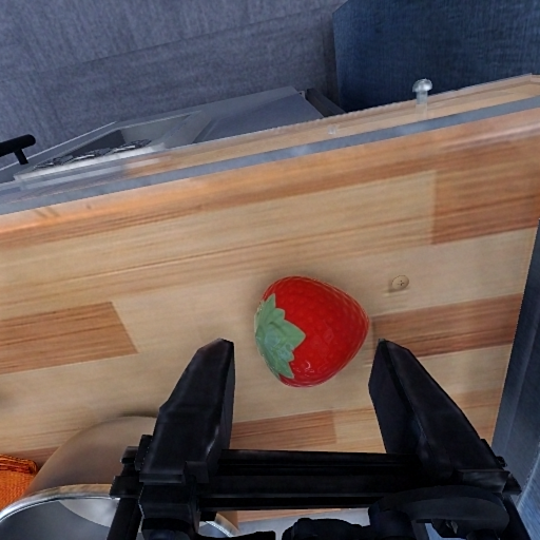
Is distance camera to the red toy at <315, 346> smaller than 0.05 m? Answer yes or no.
no

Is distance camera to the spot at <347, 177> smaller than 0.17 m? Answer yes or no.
yes

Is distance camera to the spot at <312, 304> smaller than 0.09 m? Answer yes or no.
no

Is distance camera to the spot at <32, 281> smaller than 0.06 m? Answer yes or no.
no

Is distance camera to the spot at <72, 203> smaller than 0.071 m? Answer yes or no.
no

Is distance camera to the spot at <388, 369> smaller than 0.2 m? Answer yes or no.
yes

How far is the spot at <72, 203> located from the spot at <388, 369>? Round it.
roughly 0.12 m

